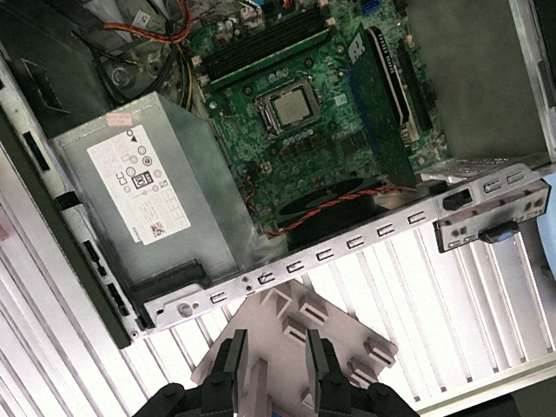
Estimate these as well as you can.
**Question:** So how far is the processor at (290, 109) from the green memory module at (243, 70)? Answer in inches.
**Answer:** 2.5

**Question:** In this picture, how far from the camera is the processor at (290, 109)? Answer in inches.
**Answer:** 12.5

**Question:** Between pixel (335, 236) and the graphics card at (367, 57), what's the distance? Answer in inches.
**Answer:** 7.0

**Question:** Give me the depth of pixel (66, 95). Answer in inches.
**Answer:** 9.8

